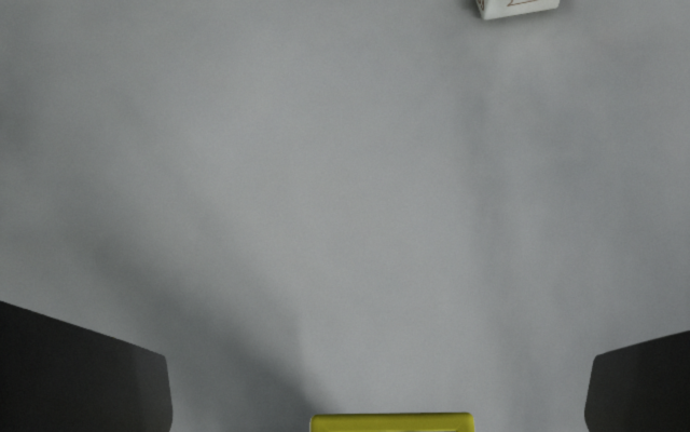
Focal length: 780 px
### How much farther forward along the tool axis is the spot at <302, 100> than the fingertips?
17.6 centimeters in the pointing direction.

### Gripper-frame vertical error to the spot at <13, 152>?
The gripper should go 2.9 centimeters down.

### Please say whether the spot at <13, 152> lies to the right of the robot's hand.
No

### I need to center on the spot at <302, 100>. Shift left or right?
Should be left.

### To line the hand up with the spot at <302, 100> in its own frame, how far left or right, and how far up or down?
To line the gripper up with the spot at <302, 100> in its own frame, it should move 2.0 centimeters to the left and 1.6 centimeters down.

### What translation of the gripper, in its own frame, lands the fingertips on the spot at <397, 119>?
You'd move 1.3 centimeters to the right, 2.1 centimeters down and 17.0 centimeters forward.

